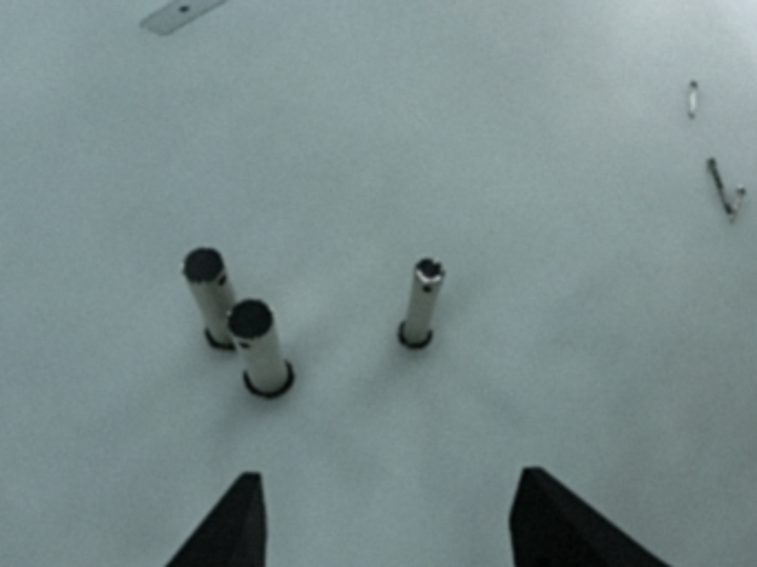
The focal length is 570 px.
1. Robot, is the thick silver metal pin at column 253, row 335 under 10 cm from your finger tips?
No.
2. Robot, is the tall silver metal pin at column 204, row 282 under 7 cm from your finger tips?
No.
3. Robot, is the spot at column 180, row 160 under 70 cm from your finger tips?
Yes.
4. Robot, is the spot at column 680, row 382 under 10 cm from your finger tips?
No.
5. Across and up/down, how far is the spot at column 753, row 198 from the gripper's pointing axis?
Right 29.6 cm, then down 2.3 cm.
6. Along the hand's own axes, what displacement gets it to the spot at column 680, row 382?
Right 17.8 cm, then down 9.7 cm, then forward 15.2 cm.
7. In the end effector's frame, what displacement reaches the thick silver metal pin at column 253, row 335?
Left 4.2 cm, then down 4.3 cm, then forward 12.1 cm.
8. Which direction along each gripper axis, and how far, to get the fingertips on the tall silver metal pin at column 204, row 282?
Left 6.4 cm, then down 3.0 cm, then forward 14.1 cm.
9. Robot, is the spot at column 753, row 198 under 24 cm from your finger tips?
No.
